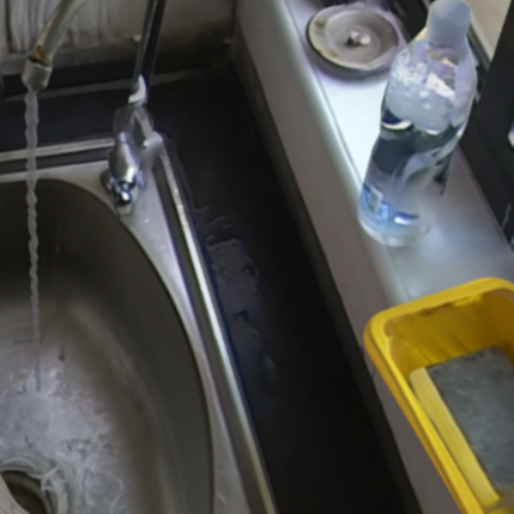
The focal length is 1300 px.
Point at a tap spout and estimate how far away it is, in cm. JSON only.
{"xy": [66, 7], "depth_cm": 98.7}
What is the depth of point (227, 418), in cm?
110.8
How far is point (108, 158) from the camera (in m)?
1.245
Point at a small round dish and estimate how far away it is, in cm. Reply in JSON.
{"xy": [332, 36], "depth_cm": 118.8}
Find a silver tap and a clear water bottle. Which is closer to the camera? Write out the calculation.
Silver tap: at (125, 194), depth ≈ 121.1 cm
Clear water bottle: at (384, 207), depth ≈ 101.4 cm
Depths: 101.4 < 121.1
Closer: clear water bottle
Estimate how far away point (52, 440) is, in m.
1.316
